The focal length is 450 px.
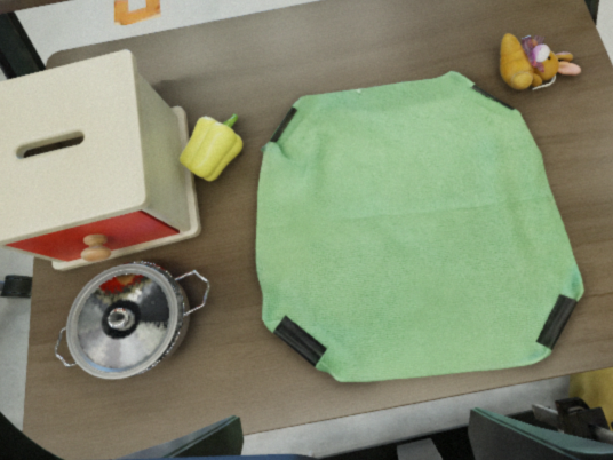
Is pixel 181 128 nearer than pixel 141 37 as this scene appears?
Yes

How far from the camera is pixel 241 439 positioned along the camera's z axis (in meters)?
0.156

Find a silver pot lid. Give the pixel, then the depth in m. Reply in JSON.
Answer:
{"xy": [121, 324], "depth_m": 0.416}

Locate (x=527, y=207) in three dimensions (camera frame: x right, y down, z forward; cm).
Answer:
(21.5, -2.3, 41.8)

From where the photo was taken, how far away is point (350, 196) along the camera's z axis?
0.451 metres

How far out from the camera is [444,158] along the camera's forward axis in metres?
0.446

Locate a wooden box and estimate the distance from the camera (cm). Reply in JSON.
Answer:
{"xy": [33, 174], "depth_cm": 38.8}

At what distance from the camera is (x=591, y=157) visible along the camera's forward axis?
0.421 m

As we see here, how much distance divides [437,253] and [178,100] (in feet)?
1.081

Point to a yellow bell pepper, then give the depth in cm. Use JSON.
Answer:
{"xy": [206, 164], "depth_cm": 45.2}

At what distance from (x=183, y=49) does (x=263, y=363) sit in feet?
1.197

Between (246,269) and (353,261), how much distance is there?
105 millimetres

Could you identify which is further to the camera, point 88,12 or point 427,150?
point 88,12

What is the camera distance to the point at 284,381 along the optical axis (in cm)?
42.1

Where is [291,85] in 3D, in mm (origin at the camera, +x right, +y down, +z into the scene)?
(-14, -163, 499)

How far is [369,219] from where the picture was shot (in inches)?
17.38

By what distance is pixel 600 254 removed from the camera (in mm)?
398

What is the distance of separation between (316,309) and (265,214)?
10.6 cm

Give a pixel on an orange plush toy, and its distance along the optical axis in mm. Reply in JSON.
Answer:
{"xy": [524, 71], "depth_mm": 428}

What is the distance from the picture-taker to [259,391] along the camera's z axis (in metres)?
0.422

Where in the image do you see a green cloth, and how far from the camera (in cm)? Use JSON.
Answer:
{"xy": [466, 250], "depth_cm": 41.9}

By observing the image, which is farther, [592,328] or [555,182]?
[555,182]
